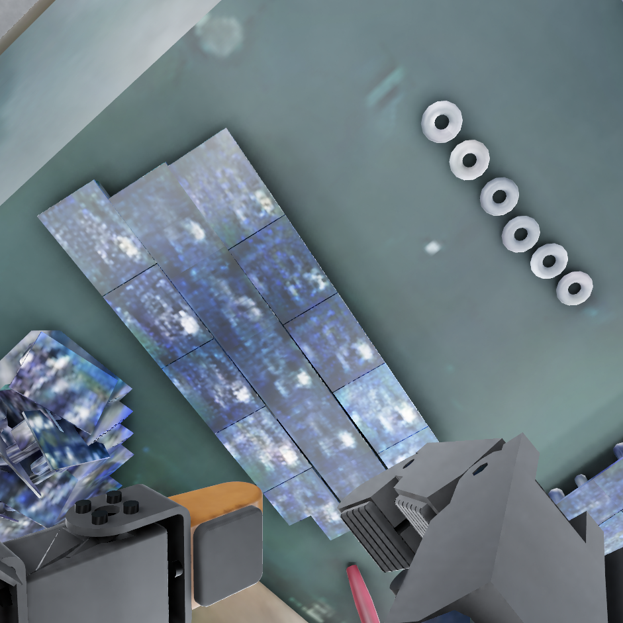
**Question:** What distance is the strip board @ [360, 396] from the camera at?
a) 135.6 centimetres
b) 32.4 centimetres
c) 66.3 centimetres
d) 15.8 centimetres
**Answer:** b

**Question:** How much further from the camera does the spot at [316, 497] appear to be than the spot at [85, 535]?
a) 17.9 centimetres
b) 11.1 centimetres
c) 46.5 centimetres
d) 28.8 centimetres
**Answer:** a

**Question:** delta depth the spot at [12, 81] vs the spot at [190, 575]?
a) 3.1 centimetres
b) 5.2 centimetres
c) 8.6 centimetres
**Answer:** c

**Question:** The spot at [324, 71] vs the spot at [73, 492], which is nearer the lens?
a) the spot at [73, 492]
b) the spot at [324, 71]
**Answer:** b

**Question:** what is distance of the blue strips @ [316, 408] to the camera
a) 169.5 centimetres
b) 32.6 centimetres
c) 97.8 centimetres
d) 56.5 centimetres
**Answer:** b

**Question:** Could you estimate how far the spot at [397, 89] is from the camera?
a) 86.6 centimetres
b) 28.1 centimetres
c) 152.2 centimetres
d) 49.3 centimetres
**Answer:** b

